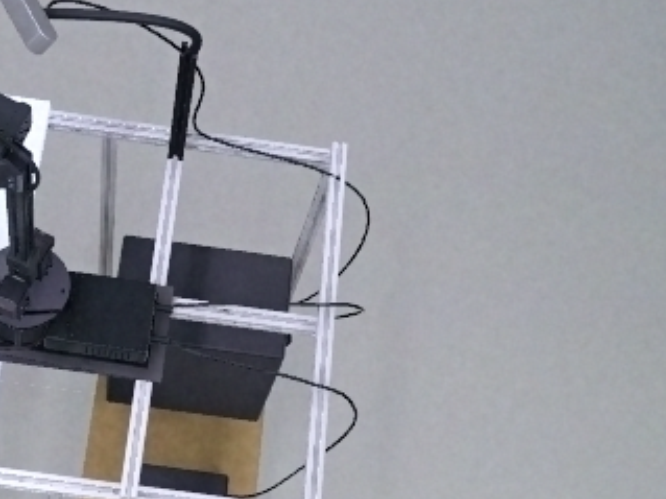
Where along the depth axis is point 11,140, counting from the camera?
112 centimetres
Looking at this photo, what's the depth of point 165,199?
156 centimetres
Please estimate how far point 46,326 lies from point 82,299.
5 centimetres
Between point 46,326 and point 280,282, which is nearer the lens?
Point 46,326
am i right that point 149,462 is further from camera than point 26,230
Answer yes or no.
Yes
